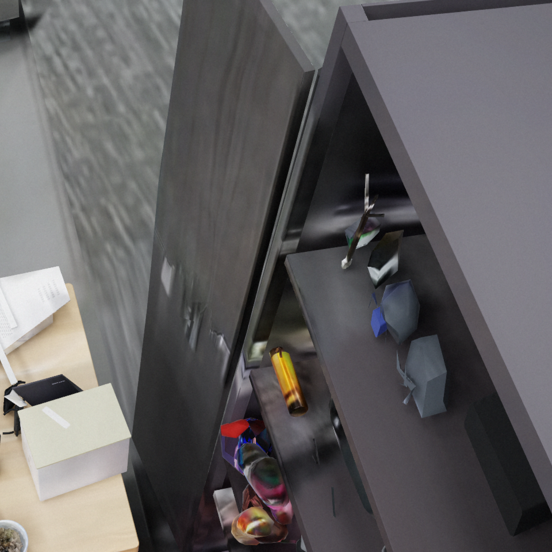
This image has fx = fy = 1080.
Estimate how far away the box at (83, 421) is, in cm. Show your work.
Real span ≈ 17.6 cm
Edge pixels: (27, 440), (120, 409)
Apparent span = sqrt((120 - 27)^2 + (440 - 409)^2) = 98 px
Distance from the camera = focal length * real span / apparent span = 1080 * 17.6 / 98 = 194.0 cm
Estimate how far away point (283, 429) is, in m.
2.02
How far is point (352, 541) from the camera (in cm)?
189.2
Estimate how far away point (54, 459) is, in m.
1.90
